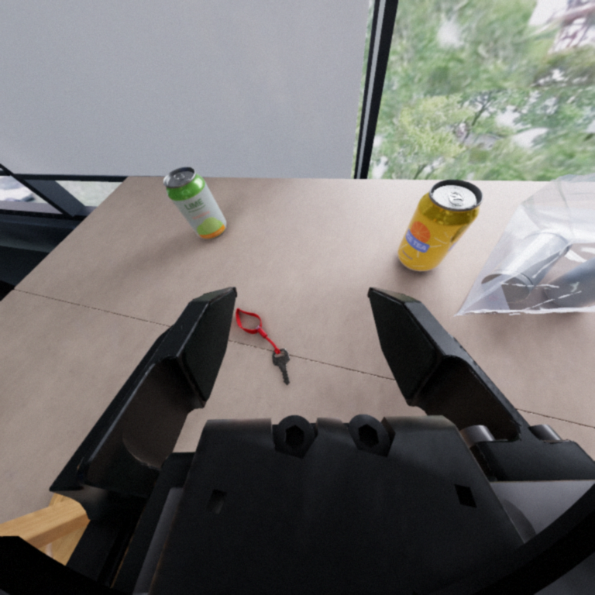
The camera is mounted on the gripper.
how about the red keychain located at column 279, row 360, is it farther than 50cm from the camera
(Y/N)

N

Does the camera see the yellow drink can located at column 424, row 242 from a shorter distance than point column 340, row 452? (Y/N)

N

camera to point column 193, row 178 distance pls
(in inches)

approx. 12.7in

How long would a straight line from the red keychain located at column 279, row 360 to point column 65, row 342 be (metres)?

approx. 0.373m

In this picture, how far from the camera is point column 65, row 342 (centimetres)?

approx. 34.0cm

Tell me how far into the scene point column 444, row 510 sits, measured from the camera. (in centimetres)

approx. 2.0cm

